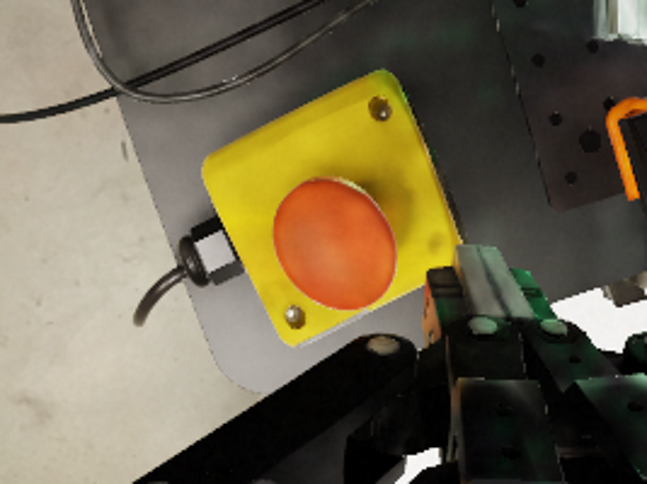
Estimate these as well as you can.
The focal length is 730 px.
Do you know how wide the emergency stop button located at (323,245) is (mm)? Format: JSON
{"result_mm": 75}

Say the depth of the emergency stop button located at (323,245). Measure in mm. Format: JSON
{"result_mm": 199}

